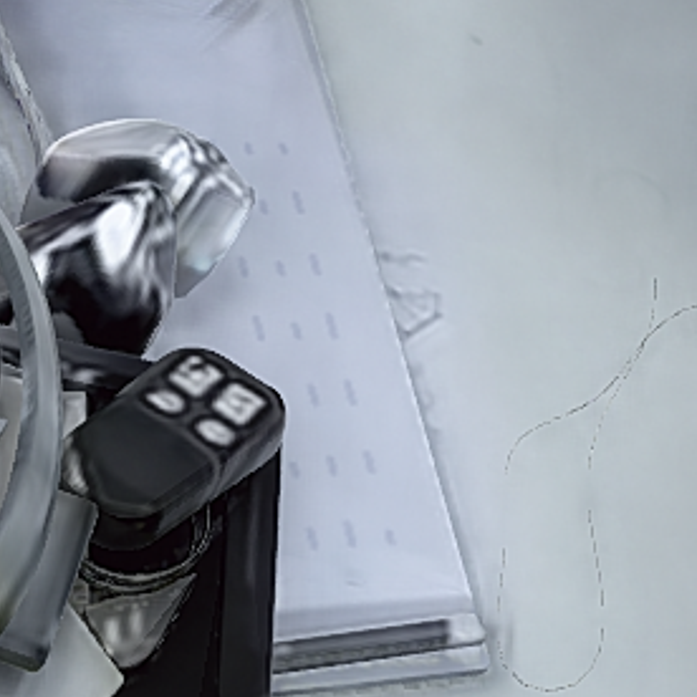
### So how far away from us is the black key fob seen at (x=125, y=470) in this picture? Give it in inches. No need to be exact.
18 in.

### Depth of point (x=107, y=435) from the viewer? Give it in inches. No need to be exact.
19 in.

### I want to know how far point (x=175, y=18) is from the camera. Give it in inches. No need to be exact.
24 in.

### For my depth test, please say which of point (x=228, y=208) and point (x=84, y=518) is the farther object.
Point (x=228, y=208).

